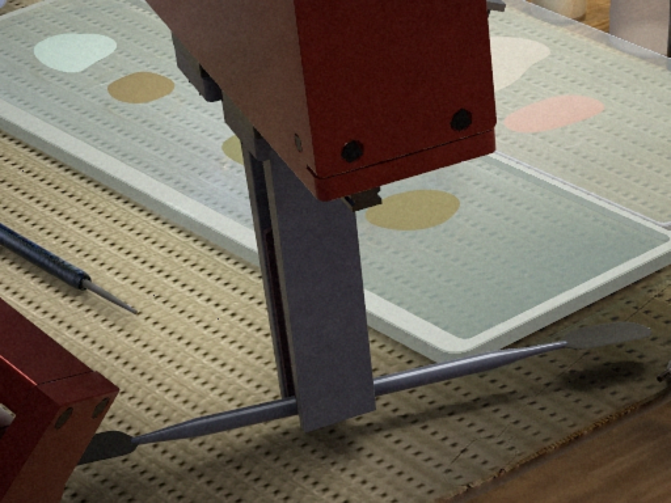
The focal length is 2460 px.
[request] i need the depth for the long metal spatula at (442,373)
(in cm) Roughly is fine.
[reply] 66 centimeters
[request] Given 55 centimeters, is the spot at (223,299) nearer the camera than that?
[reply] no
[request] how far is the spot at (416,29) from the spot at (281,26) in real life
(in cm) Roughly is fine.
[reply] 3 centimeters
